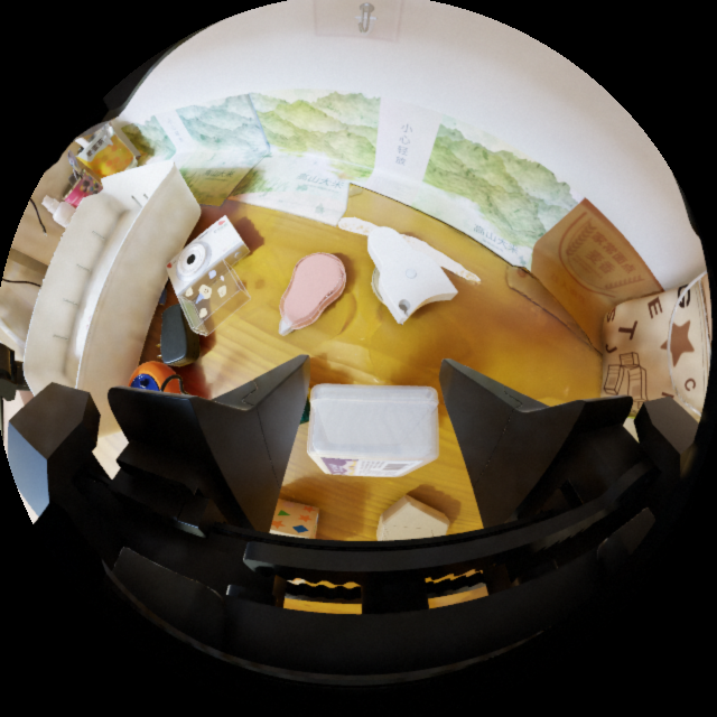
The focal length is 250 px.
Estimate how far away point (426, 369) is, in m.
0.223
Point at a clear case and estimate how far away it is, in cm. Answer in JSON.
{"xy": [207, 291], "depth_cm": 20.0}
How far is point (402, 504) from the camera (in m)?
0.192
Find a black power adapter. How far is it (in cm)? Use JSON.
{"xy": [178, 336], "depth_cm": 19.9}
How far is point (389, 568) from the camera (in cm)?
2.4
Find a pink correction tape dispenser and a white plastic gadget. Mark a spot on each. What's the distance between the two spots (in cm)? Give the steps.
Pink correction tape dispenser: at (303, 290), depth ≈ 21.3 cm
White plastic gadget: at (399, 279), depth ≈ 19.4 cm
Difference in the image plane ≈ 8.2 cm
Depth difference = 21.3 − 19.4 = 1.9 cm
Distance = √(difference in the image plane² + depth difference²) = √(8.2² + 1.9²) = 8.4 cm
